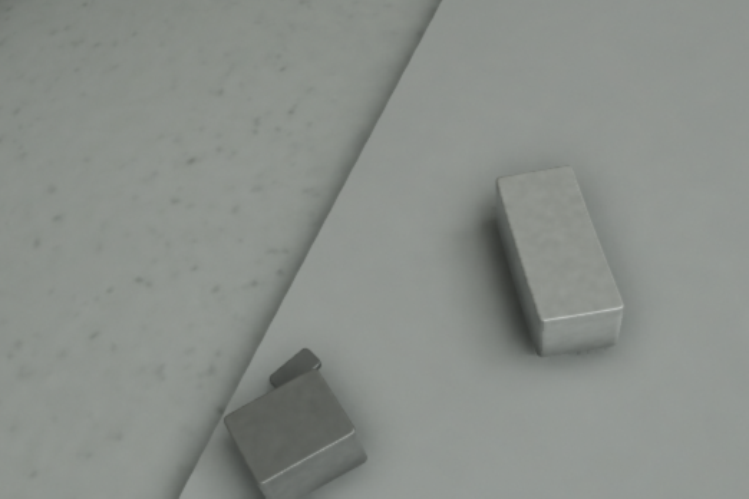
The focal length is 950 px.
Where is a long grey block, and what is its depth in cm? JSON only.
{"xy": [561, 273], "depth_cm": 23.1}
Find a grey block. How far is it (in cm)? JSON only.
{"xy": [286, 445], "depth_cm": 22.2}
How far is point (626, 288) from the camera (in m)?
0.247
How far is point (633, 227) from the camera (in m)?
0.257
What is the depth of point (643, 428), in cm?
22.6
